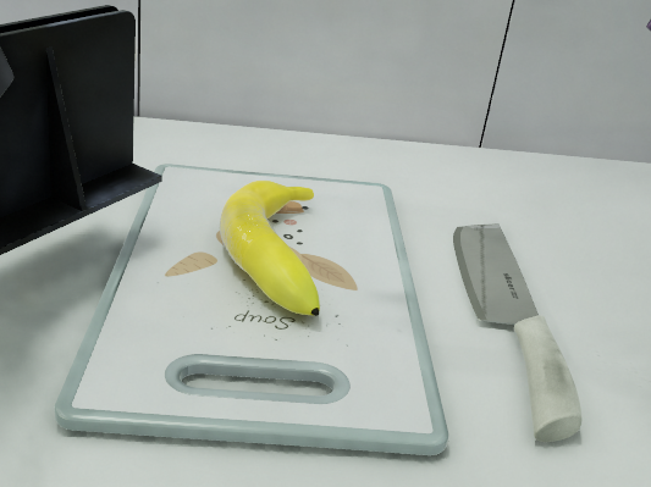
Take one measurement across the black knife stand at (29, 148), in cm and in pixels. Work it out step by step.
Real span ≈ 13.3 cm
Edge pixels: (7, 23), (45, 234)
Span in the image = √((45 - 7)² + (234 - 23)²) = 214 px
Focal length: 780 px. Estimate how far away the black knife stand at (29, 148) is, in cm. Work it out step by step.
Depth = focal length · real span / span in the image = 780 · 13.3 / 214 = 48.5 cm
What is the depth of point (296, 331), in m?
0.53
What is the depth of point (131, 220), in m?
0.67
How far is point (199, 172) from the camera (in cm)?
74.3
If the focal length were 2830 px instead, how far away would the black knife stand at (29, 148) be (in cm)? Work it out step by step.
Depth = focal length · real span / span in the image = 2830 · 13.3 / 214 = 175.9 cm
